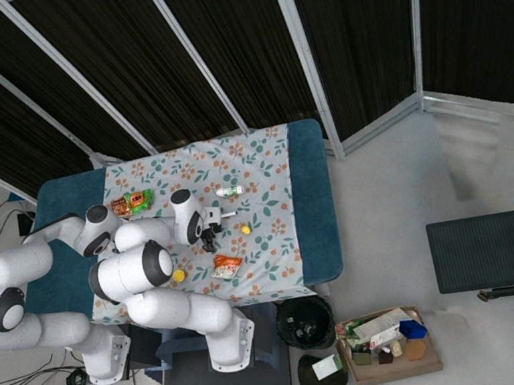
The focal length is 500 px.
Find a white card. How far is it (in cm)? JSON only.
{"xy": [326, 365], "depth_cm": 219.4}
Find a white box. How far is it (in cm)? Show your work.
Location: (384, 323)
Edge pixels: (358, 336), (405, 313)
Size in the image = sqrt((405 - 358)**2 + (336 - 313)**2) = 52 px
Real size ~ 21.3 cm
Distance = focal length * real size / size in the image = 500 * 21.3 / 52 = 204.8 cm
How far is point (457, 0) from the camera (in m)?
1.907
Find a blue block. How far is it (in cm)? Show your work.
Location: (409, 325)
Edge pixels: (398, 330), (425, 328)
Size in the image = sqrt((425 - 398)**2 + (330 - 328)**2) = 27 px
Real size ~ 10.4 cm
Distance = focal length * real size / size in the image = 500 * 10.4 / 27 = 192.6 cm
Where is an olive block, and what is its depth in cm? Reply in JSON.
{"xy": [366, 357], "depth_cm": 206.1}
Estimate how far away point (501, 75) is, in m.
2.216
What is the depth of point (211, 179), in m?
2.126
